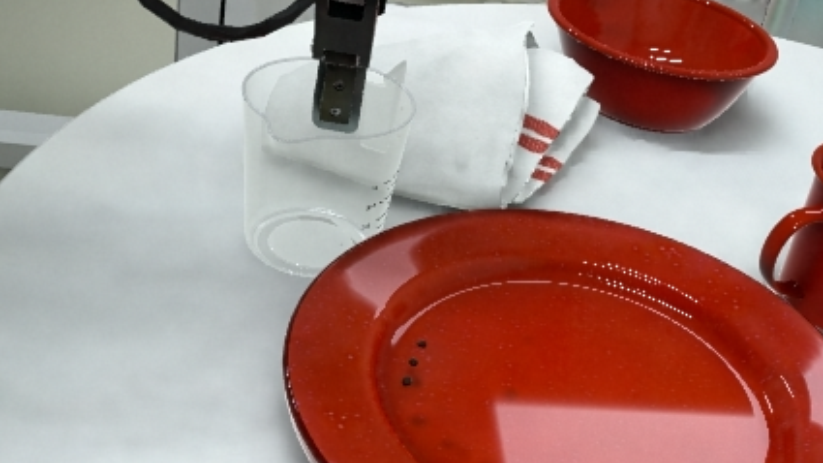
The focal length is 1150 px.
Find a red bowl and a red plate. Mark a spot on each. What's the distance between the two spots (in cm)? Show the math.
Red bowl: pixel (684, 51), depth ≈ 87.1 cm
Red plate: pixel (457, 427), depth ≈ 47.4 cm
Offset across the image ≈ 24.9 cm
Depth offset = 87.1 - 47.4 = 39.7 cm
Total distance = √(offset across the image² + depth offset²) = √(24.9² + 39.7²) = 46.9 cm
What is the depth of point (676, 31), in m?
0.872
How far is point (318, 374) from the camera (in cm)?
46.5
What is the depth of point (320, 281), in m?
0.517
